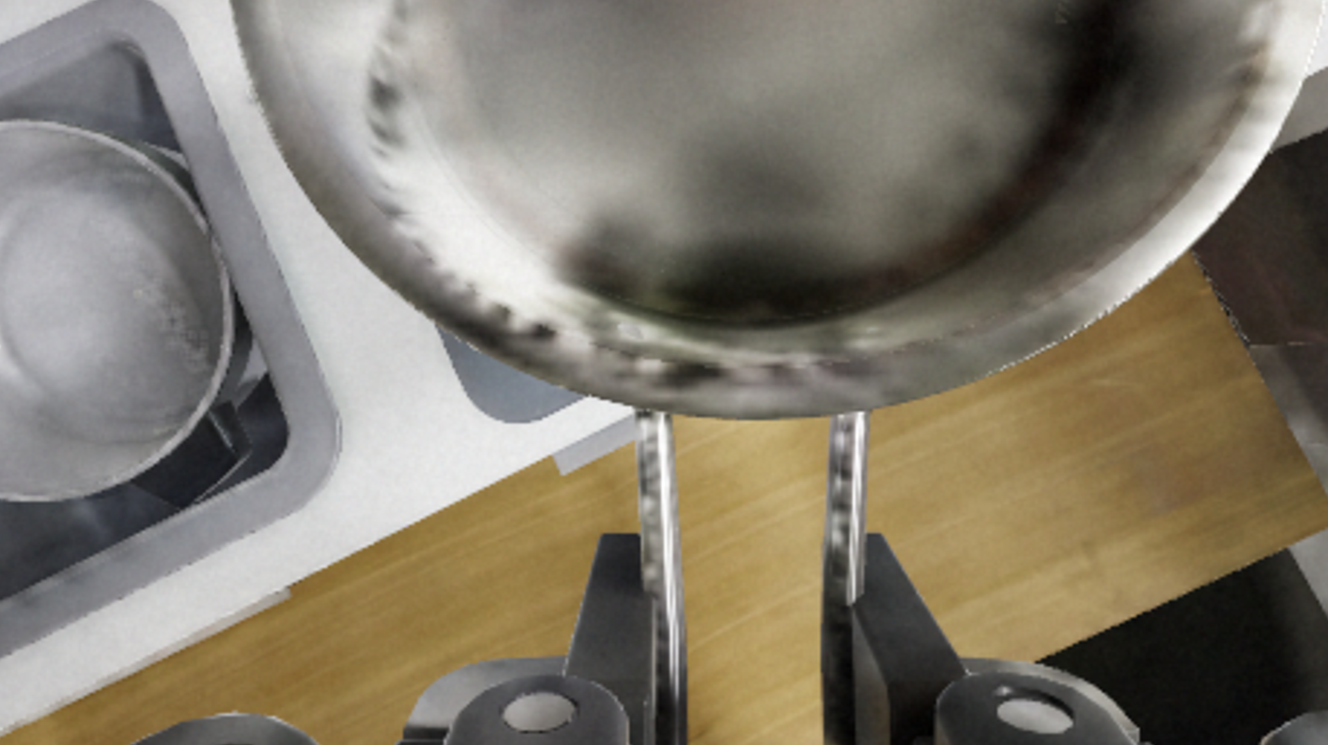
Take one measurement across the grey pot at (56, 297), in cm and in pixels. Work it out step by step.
Actual size ~ 12.5 cm
Edge pixels: (36, 501), (54, 121)
Apparent size = sqrt((54 - 36)**2 + (501 - 121)**2) = 380 px
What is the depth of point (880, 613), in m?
0.07
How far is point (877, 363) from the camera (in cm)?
8.1
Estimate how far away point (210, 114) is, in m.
0.27
